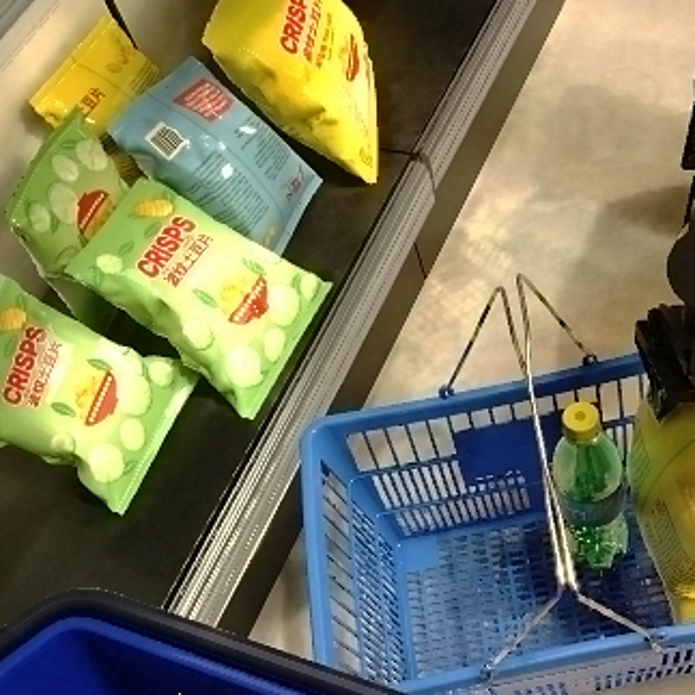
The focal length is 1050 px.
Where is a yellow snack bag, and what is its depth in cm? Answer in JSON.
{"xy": [265, 35], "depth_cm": 98.9}
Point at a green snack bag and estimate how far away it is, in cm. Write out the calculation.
Location: (231, 315)
Opposite edges: (94, 236), (291, 352)
Size in the image = sqrt((291 - 94)^2 + (352 - 236)^2) = 229 px
Physical size ≈ 19.9 cm
Distance = focal length * physical size / size in the image = 1050 * 19.9 / 229 = 91.2 cm
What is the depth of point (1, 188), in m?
1.001
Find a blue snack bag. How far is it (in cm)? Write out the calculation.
Location: (235, 145)
Opposite edges: (145, 92), (292, 229)
Size in the image = sqrt((292 - 145)^2 + (229 - 92)^2) = 201 px
Physical size ≈ 18.5 cm
Distance = focal length * physical size / size in the image = 1050 * 18.5 / 201 = 96.6 cm
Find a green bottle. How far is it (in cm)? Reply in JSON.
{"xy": [575, 463], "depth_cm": 87.5}
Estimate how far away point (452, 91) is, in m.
1.139
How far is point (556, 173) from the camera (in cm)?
133.4
